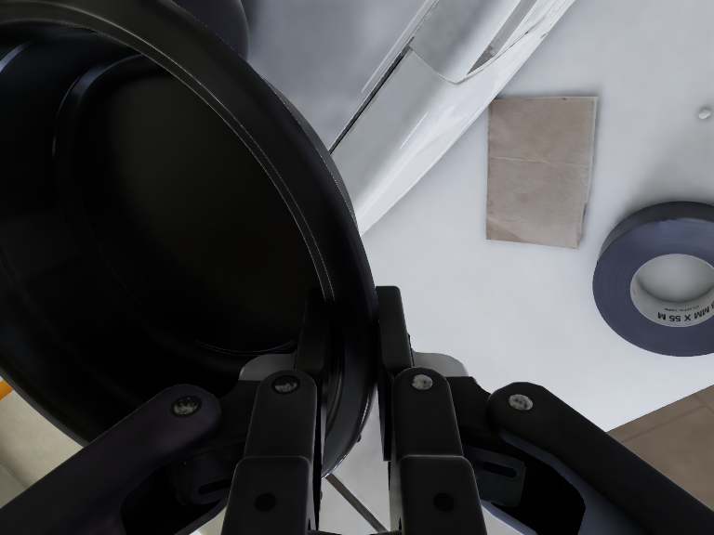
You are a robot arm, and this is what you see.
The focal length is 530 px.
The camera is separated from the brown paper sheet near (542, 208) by 596 mm.
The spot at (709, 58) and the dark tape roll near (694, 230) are 153 mm apart.
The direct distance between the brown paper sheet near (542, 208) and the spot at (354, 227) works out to 521 mm.
